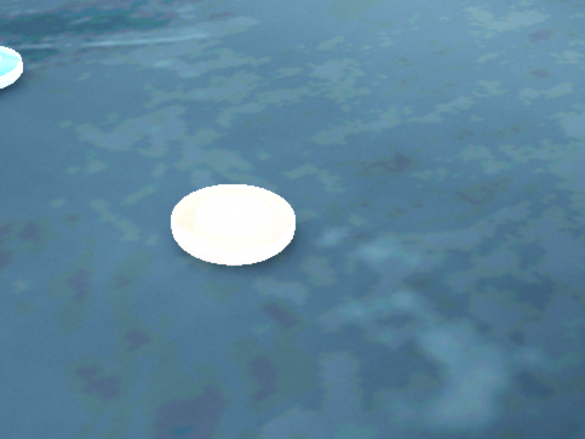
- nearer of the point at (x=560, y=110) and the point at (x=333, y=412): the point at (x=333, y=412)
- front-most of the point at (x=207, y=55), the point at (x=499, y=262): the point at (x=499, y=262)
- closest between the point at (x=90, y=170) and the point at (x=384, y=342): the point at (x=384, y=342)
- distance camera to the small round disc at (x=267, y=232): 8.3 in
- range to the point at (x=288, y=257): 8.4 in
